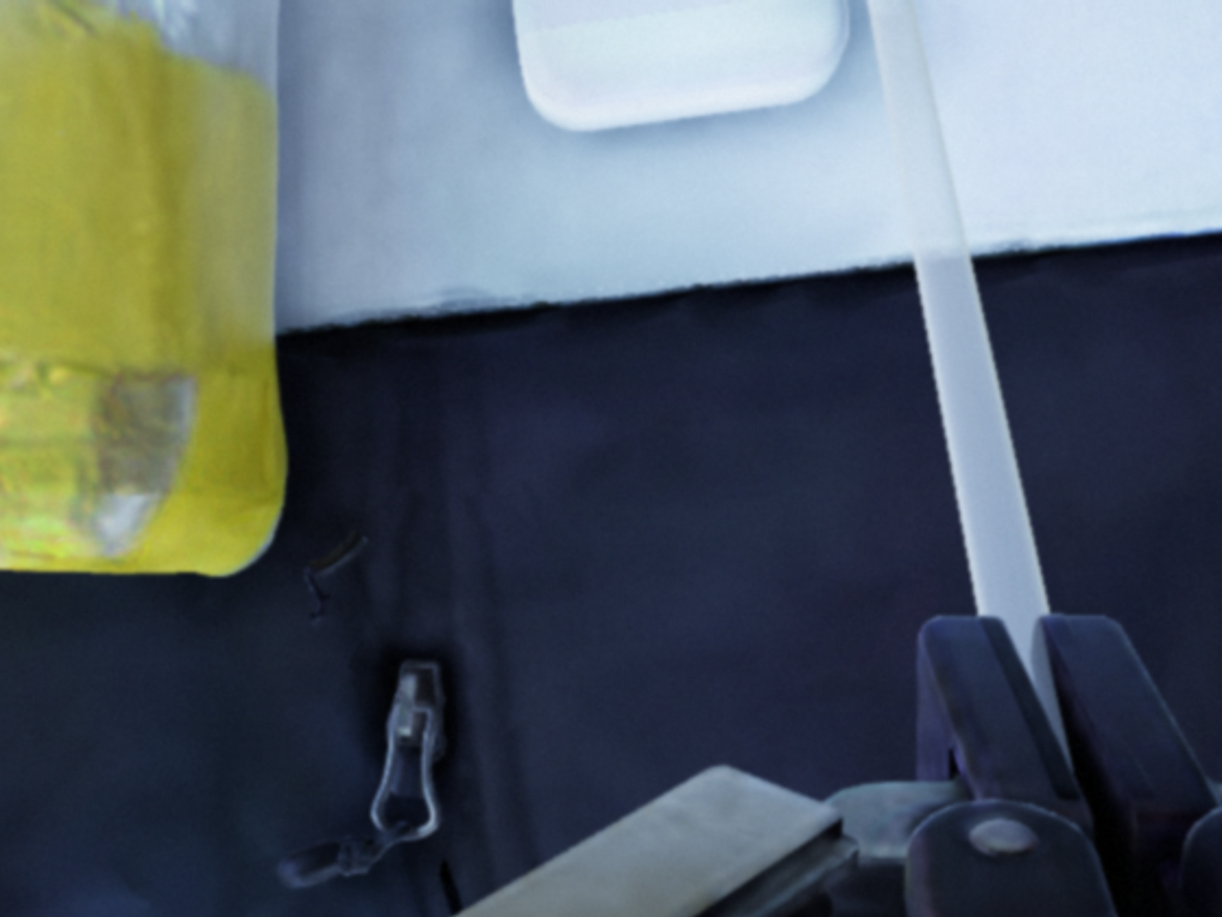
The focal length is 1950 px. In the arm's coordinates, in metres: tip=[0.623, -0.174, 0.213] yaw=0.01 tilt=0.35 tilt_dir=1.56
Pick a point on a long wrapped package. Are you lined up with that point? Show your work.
Long wrapped package: pixel (12, 367)
Spot straight below the gripper: (817, 627)
Offset right in the image: about -0.120 m
Offset up in the image: about 0.037 m
Image right, in the arm's axes = (cos(yaw), sin(yaw)) = (cos(0.01), sin(0.01)) = (1.000, 0.010)
Image up, in the arm's axes = (-sin(yaw), cos(yaw)) = (-0.010, 1.000)
Move = offset right * image right + offset up * image up = -0.120 * (1.000, 0.010) + 0.037 * (-0.010, 1.000) = (-0.120, 0.036) m
New position = tip + move = (0.623, -0.174) + (-0.120, 0.036) = (0.503, -0.138) m
Distance to move = sqrt((-0.120)^2 + 0.036^2) = 0.125 m
Lined up (within 0.02 m)? 0.125 >= 0.02, so no
